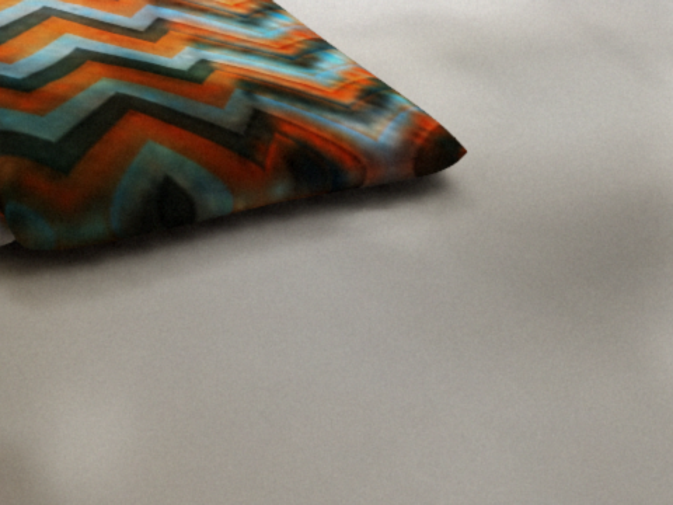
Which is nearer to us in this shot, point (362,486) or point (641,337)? point (362,486)
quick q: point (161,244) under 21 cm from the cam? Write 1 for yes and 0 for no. 1
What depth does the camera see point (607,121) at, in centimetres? 19 cm
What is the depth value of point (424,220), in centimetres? 15 cm
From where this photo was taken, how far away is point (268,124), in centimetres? 14 cm
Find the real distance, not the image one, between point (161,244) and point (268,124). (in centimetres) 3 cm
